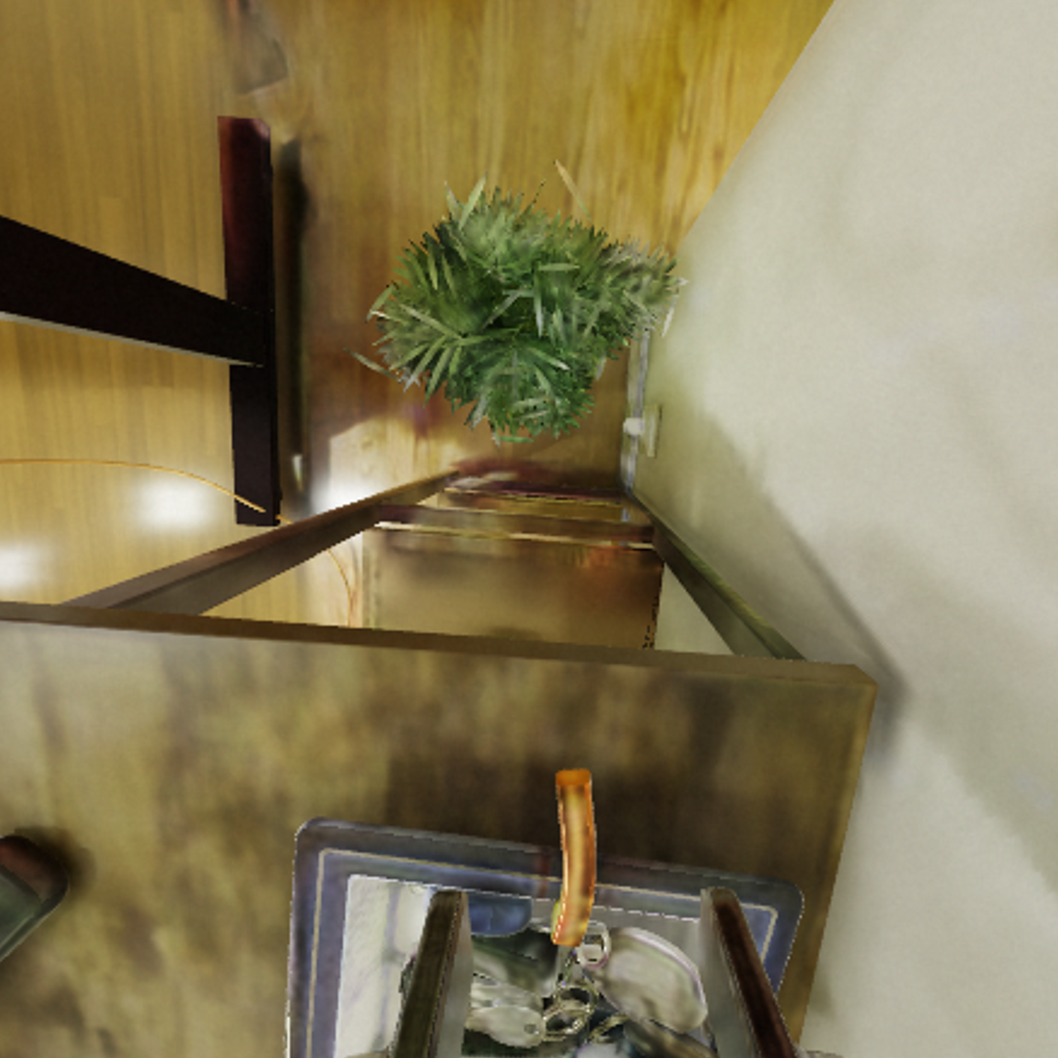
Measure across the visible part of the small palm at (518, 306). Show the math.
Physical size ~ 22.8 cm
Edges: (410, 243), (606, 359)
Size in pixels = sqrt((606 - 410)**2 + (359 - 243)**2) = 228 px
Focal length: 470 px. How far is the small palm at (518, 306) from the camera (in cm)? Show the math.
Depth = focal length * physical size / size in pixels = 470 * 22.8 / 228 = 47.0 cm
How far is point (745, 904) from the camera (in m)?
0.151
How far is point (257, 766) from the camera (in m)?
0.173
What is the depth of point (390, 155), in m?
0.811
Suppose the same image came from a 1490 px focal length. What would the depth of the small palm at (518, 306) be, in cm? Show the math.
Depth = focal length * physical size / size in pixels = 1490 * 22.8 / 228 = 149.0 cm
